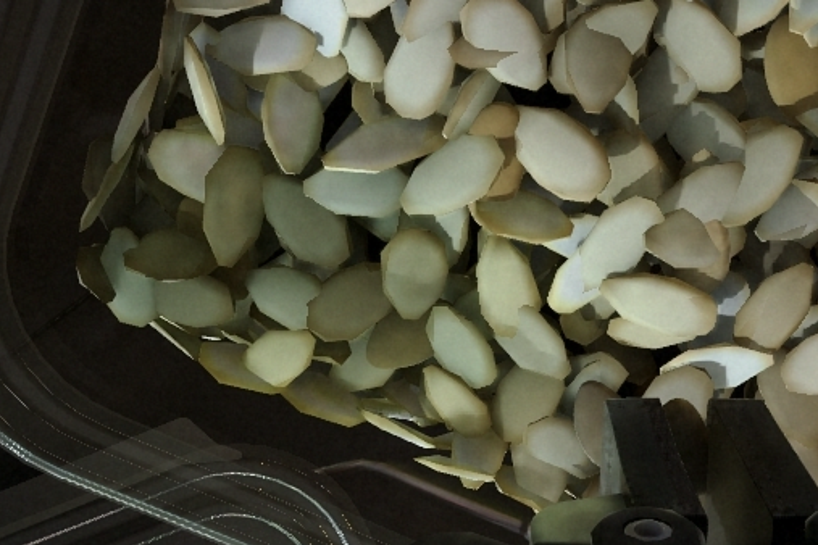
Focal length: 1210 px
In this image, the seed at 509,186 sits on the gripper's left.
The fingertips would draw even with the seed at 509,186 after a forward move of 3.9 cm.
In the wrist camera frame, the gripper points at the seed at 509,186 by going up.
